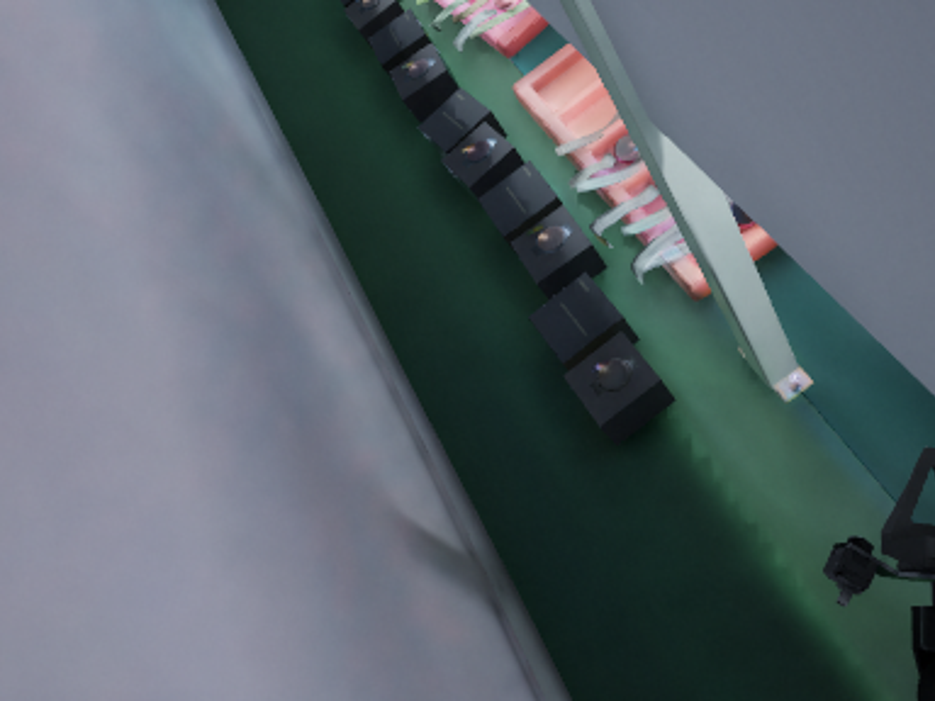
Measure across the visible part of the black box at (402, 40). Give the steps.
Physical size ≈ 9.6 cm
Opposite edges: (377, 58), (422, 27)
Size in pixels = √((422 - 377)² + (58 - 27)²) = 55 px
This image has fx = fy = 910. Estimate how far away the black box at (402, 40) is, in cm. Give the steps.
Depth = focal length × physical size / size in pixels = 910 × 9.6 / 55 = 158.8 cm
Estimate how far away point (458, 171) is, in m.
1.371
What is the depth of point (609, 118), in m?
1.352
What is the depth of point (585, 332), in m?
1.123
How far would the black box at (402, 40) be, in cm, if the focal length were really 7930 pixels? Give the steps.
Depth = focal length × physical size / size in pixels = 7930 × 9.6 / 55 = 1384.1 cm
